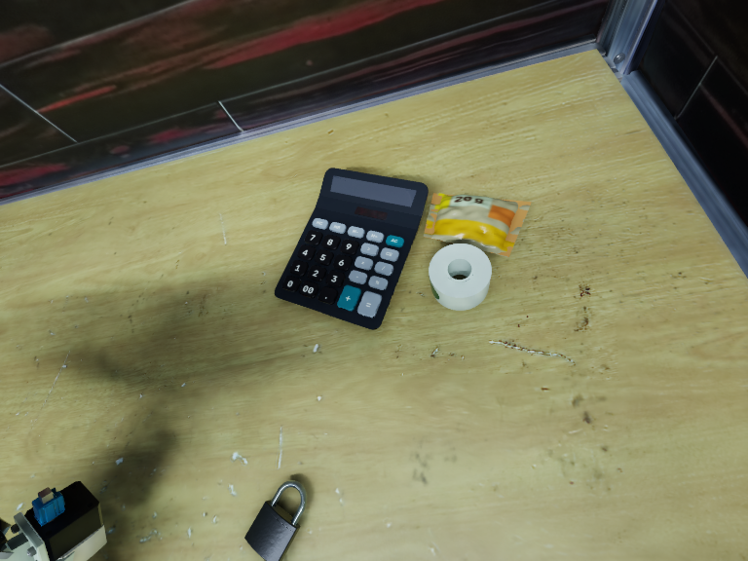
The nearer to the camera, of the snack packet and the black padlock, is the black padlock.
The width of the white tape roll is 0.050 m.
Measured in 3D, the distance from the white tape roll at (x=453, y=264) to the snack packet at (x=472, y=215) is 0.058 m.
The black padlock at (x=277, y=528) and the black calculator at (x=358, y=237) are 0.252 m apart.
